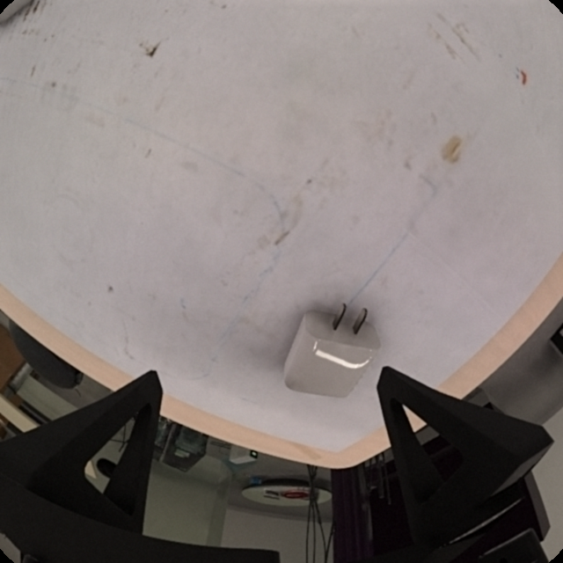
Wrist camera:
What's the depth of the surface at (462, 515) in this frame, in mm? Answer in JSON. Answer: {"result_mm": 43}
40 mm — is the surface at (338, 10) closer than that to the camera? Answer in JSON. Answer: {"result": false}
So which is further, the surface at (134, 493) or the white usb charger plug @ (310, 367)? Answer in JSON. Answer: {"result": "white usb charger plug @ (310, 367)"}
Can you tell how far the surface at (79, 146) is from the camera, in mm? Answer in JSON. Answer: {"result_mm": 114}
